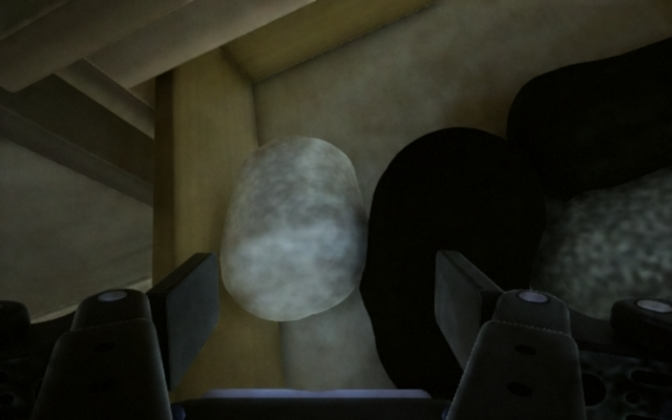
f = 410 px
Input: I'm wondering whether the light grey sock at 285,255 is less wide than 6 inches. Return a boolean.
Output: True
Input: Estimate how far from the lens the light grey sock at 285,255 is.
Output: Roughly 6.6 inches
